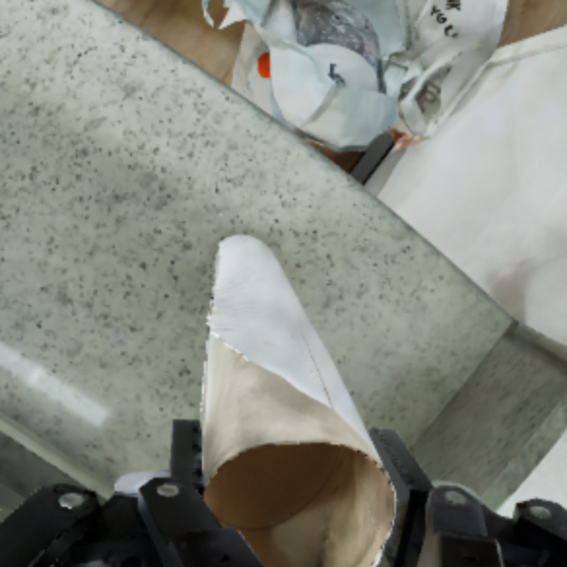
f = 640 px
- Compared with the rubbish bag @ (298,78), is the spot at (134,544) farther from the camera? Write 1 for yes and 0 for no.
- 0
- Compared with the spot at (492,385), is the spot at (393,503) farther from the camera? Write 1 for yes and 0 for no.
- 0
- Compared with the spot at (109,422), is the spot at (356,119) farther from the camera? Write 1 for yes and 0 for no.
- 1
